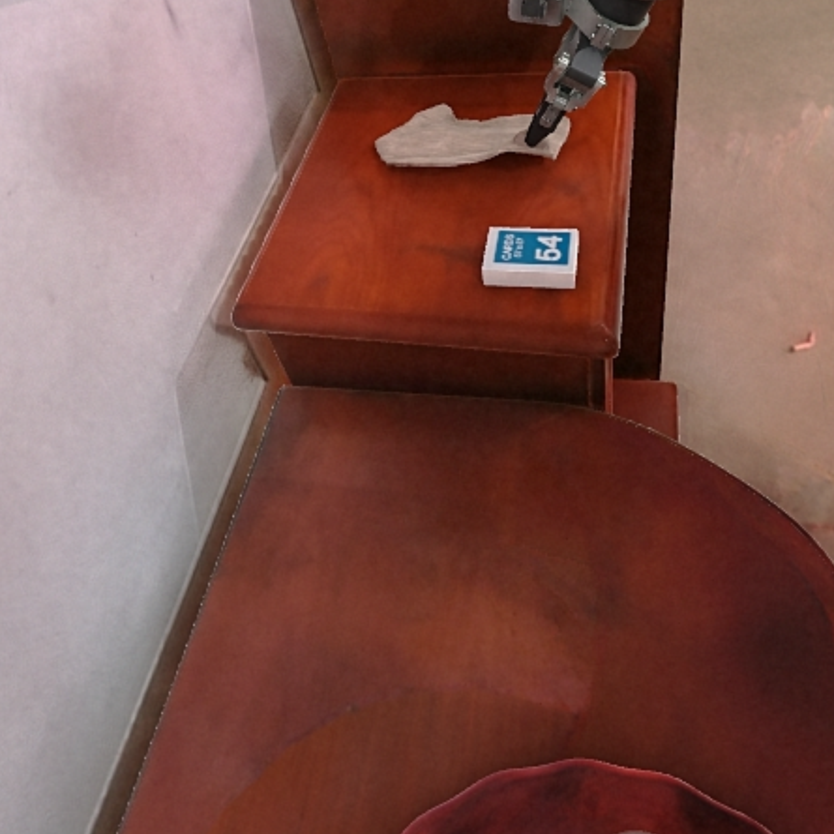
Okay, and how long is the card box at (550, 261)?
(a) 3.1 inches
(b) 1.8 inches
(a)
